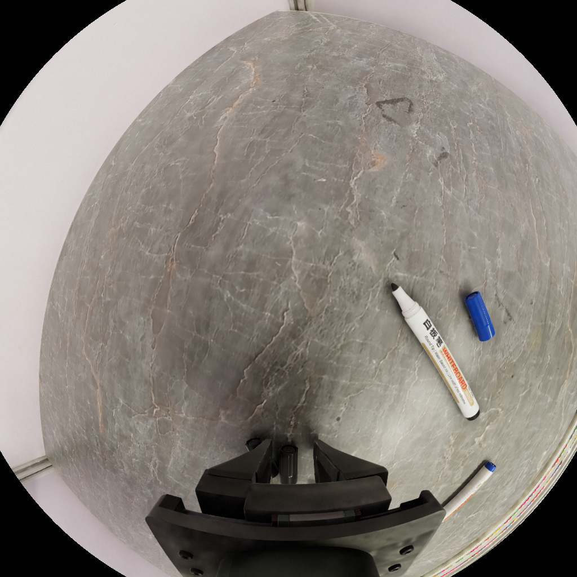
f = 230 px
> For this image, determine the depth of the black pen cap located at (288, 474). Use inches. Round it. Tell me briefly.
Maybe 5 inches.
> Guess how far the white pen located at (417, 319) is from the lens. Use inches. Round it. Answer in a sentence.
It's 5 inches away.
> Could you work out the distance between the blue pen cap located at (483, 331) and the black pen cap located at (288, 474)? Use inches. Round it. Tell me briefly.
About 7 inches apart.
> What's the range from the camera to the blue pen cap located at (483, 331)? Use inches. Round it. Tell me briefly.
Somewhere near 5 inches.
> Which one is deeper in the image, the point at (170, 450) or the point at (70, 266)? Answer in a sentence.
That would be the point at (70, 266).
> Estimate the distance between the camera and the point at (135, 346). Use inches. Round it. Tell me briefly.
7 inches, roughly.
